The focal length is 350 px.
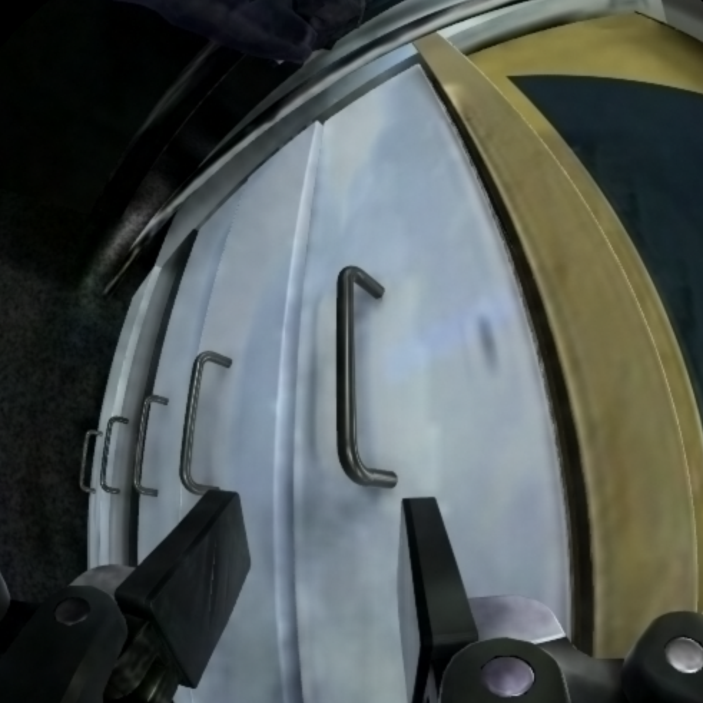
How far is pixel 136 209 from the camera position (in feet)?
2.82

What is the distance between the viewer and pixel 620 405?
0.09 meters

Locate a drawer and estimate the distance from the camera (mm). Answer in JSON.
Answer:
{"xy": [96, 546], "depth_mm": 379}

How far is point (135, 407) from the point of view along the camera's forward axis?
413 mm

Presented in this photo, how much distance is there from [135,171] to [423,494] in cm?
94.0

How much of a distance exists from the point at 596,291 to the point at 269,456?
189 millimetres

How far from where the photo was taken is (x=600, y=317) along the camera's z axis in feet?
0.35

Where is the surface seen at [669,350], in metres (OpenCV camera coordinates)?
(0.168, -0.006, 0.130)

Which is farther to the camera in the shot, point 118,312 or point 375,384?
point 118,312

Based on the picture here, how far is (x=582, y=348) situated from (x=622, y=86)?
0.33 m

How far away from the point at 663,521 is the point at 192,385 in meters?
0.27

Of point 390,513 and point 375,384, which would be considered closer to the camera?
point 390,513

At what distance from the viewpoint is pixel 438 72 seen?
10.19 inches

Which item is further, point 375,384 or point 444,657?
point 375,384

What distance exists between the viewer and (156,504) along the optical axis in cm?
29.6

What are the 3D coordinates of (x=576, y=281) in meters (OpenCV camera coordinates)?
(0.090, -0.031, 0.119)

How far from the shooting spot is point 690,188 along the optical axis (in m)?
0.14

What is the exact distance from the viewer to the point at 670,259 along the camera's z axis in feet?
0.46
